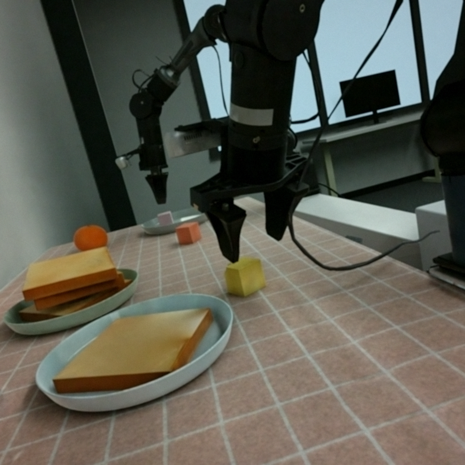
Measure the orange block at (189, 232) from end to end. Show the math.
True span ≈ 4.6 cm
Endpoints: (177, 236), (199, 230)
Span in pixels = √((199 - 177)² + (236 - 230)²) = 23 px
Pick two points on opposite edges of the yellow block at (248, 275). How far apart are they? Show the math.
True span ≈ 4.7 cm
Endpoints: (225, 281), (263, 272)
Span in pixels = √((263 - 225)² + (281 - 272)²) = 39 px
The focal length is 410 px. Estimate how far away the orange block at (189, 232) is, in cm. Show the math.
Depth = focal length · true span / span in pixels = 410 · 4.6 / 23 = 82.0 cm
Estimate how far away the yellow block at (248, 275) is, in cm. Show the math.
Depth = focal length · true span / span in pixels = 410 · 4.7 / 39 = 49.4 cm
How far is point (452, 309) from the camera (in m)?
0.341
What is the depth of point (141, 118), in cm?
95.5
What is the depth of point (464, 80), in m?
0.361
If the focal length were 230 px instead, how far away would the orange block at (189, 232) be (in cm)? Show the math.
Depth = focal length · true span / span in pixels = 230 · 4.6 / 23 = 46.0 cm
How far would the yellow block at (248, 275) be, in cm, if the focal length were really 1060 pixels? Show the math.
Depth = focal length · true span / span in pixels = 1060 · 4.7 / 39 = 127.7 cm
